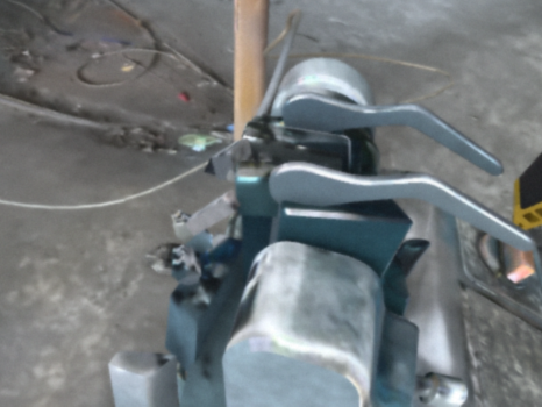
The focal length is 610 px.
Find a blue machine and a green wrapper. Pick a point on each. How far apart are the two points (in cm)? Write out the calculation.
Blue machine: pixel (319, 305), depth ≈ 29.3 cm
Green wrapper: pixel (194, 144), depth ≈ 206.6 cm
Gap in the image plane ≈ 34.5 cm
Depth gap = 206.6 - 29.3 = 177.3 cm
Distance = √(gap in the image plane² + depth gap²) = √(34.5² + 177.3²) = 180.6 cm
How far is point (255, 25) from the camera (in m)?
1.786
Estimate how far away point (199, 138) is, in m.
2.088
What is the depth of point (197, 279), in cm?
39.8
